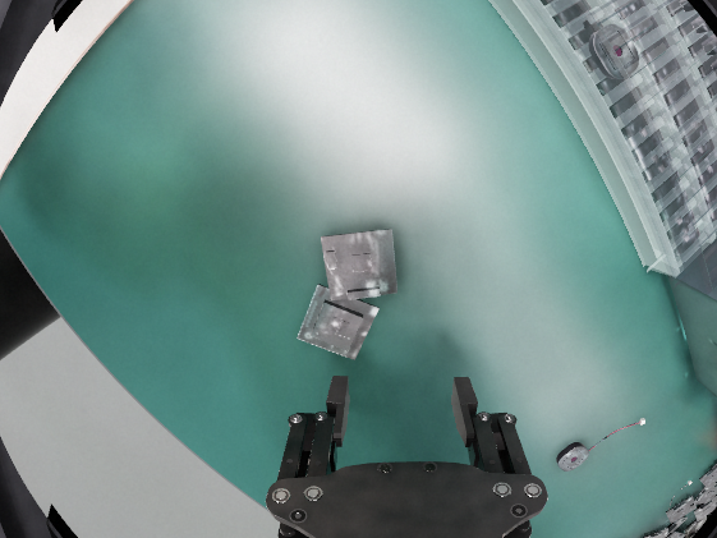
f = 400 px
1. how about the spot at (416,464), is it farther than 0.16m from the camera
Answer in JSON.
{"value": false}
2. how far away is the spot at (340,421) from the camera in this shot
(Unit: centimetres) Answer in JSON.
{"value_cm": 15.1}
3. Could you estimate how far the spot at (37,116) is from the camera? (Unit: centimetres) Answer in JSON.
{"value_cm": 19.9}
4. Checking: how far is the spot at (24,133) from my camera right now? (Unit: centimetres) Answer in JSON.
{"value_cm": 20.0}
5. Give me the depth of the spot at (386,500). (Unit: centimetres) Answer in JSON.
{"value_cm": 11.0}
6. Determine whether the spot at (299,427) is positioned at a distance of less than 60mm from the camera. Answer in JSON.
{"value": false}
